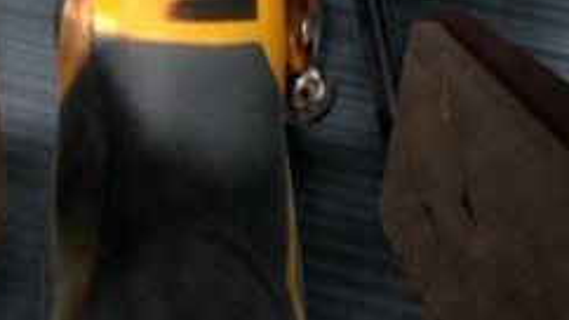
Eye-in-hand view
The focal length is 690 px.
Give the 3D distance separating point (x=266, y=5) and point (x=154, y=95). I need it in centimetres. Leave out the unit.
1.9

I'd like the distance from the camera to the link rods at (x=379, y=27). I need it in centimetres. Leave out the unit.
11.0

In three-dimensional space, how far apart are point (x=410, y=260) and point (x=339, y=55), in centimetres? Leave out the unit.
5.5

What distance is point (x=266, y=5) from the camera at, in centimetres? Leave out the unit.
8.8

Work out whether point (x=313, y=107) or point (x=410, y=260) is the more distant one.
point (x=313, y=107)

Of the two, point (x=311, y=215) and point (x=154, y=95), which one is farther back?
point (x=311, y=215)

